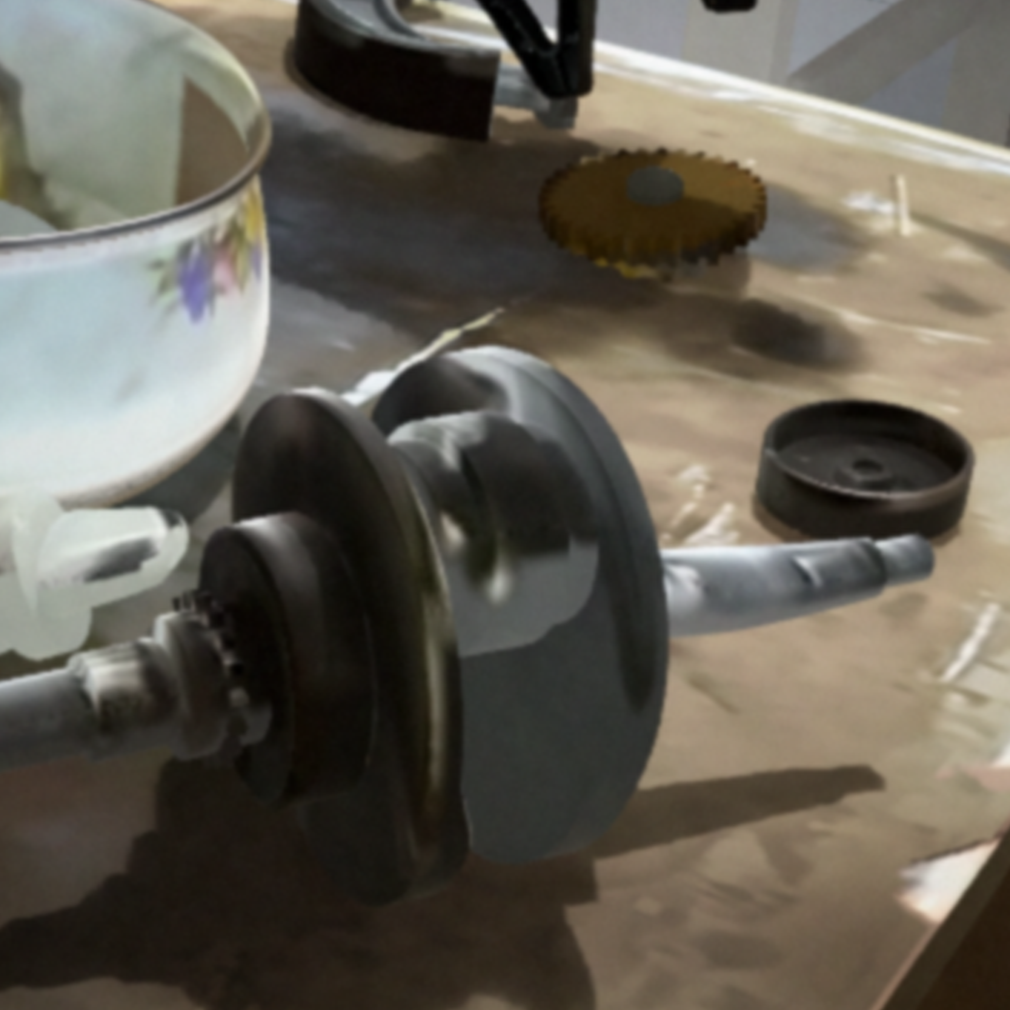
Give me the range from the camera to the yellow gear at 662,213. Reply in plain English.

I'd estimate 0.889 m.

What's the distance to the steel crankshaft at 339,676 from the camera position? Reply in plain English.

Approximately 0.591 m.

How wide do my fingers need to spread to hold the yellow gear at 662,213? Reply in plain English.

About 0.065 m, judging by the image.

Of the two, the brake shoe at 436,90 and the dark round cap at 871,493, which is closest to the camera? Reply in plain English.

The dark round cap.

